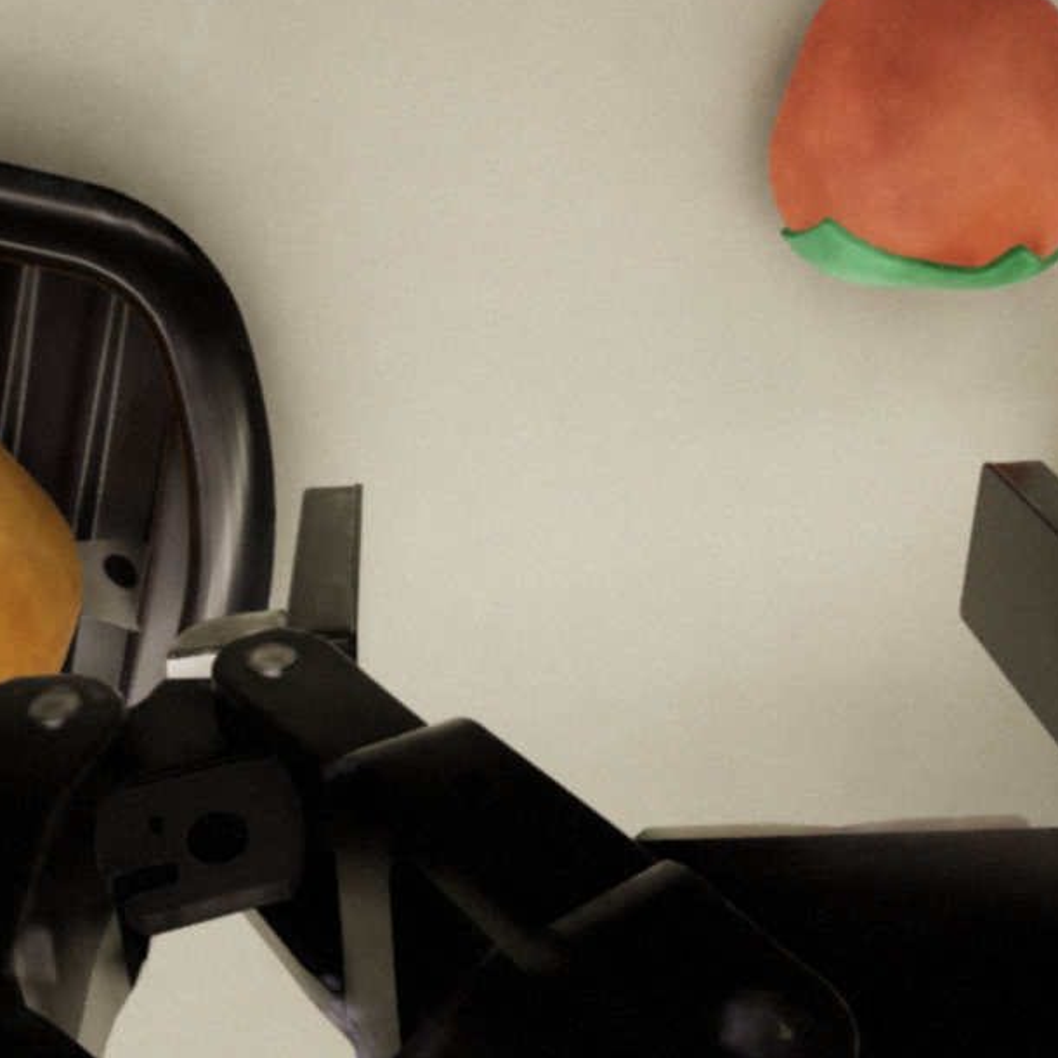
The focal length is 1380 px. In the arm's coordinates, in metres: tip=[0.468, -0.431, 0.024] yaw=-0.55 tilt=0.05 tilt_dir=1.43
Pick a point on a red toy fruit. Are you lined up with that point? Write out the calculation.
Red toy fruit: pixel (975, 150)
Where the gripper would land: (576, 319)
Offset right in the image ≈ 0.055 m
Offset up in the image ≈ 0.037 m
Image right, in the arm's axes = (cos(yaw), sin(yaw)) = (cos(-0.55), sin(-0.55)) = (0.853, -0.523)
Image up, in the arm's axes = (-sin(yaw), cos(yaw)) = (0.523, 0.853)
Move = offset right × image right + offset up × image up = 0.055 × (0.853, -0.523) + 0.037 × (0.523, 0.853) = (0.066, 0.003) m
New position = tip + move = (0.468, -0.431) + (0.066, 0.003) = (0.534, -0.428) m
Length of the move = √(0.066² + 0.003²) = 0.066 m
Lined up (within 0.02 m)? 0.066 ≥ 0.02, so no
